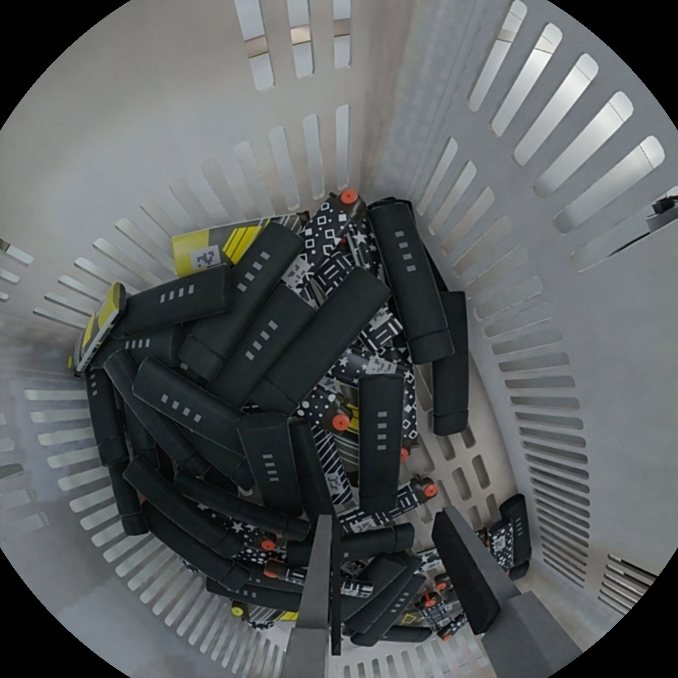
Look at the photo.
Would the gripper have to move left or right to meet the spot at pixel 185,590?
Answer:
From what I can see, left.
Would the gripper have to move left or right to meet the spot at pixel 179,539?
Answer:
From what I can see, left.
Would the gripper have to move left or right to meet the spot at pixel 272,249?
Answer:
From what I can see, left.
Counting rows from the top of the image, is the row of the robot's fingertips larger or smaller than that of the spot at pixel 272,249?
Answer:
The row number is larger for the robot's fingertips.
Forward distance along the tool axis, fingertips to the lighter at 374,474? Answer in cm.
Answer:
That'd be 5.2 cm.
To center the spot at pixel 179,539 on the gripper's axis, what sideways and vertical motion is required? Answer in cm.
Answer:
Move 11.2 cm left and 5.7 cm down.
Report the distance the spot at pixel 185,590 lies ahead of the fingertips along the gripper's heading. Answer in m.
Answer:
Approx. 0.028 m.
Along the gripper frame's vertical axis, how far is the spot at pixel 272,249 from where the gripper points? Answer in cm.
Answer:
Go 10.4 cm up.
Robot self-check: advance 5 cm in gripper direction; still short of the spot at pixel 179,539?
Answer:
No
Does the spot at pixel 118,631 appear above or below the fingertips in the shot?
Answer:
In the shot, the spot at pixel 118,631 is below the fingertips.
